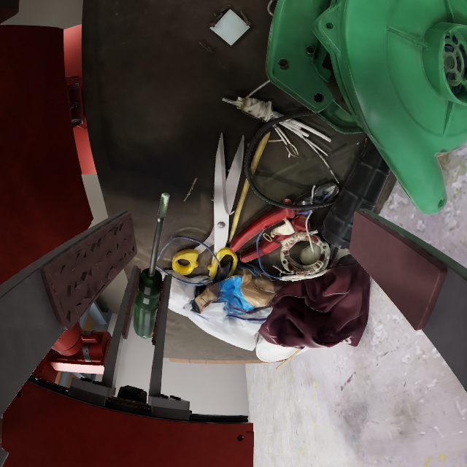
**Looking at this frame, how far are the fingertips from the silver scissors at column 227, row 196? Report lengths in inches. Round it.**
10

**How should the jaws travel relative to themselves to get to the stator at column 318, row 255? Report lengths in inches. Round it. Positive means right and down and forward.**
(+5, +5, +10)

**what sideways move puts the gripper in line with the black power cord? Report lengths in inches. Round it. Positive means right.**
+3

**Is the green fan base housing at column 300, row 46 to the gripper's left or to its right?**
right

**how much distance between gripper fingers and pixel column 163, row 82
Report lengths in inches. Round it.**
10

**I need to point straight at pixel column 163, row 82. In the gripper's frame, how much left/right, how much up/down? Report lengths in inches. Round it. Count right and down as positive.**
(-4, -5)

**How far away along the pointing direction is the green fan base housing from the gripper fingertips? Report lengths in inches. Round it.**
4

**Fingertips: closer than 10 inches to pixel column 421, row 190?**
yes

